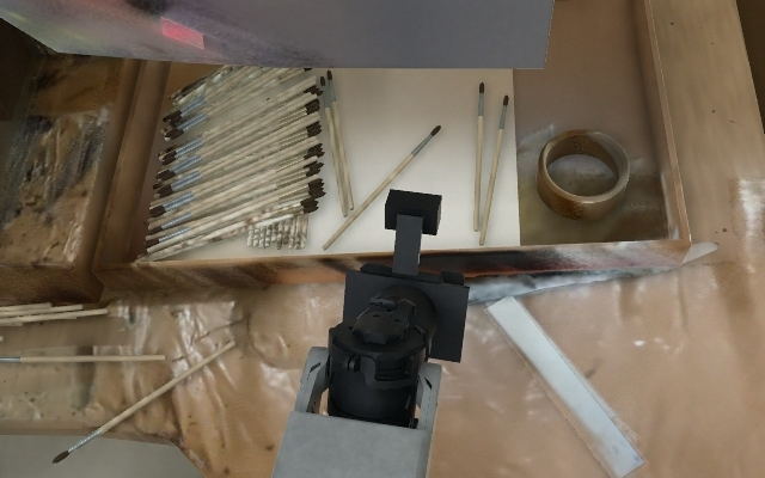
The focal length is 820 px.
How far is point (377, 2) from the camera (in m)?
0.495
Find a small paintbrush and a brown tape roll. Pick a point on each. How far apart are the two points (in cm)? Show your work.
Small paintbrush: pixel (242, 175), depth ~ 91.1 cm
Brown tape roll: pixel (554, 201), depth ~ 86.1 cm
Difference across the image ~ 33.9 cm
Depth difference = 91.1 - 86.1 = 5.0 cm
Straight-line distance = sqrt(difference across the image**2 + depth difference**2) = sqrt(33.9**2 + 5.0**2) = 34.3 cm
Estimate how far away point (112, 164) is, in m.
0.899
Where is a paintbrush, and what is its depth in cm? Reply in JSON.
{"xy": [325, 100], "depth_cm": 96.8}
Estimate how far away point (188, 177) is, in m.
0.919
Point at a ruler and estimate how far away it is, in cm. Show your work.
Position in the image: (527, 345)
Edge pixels: (497, 302), (629, 472)
Apparent size = sqrt((629 - 497)**2 + (472 - 302)**2) = 215 px
Actual size ~ 20.3 cm
Depth = focal length * actual size / apparent size = 820 * 20.3 / 215 = 77.4 cm
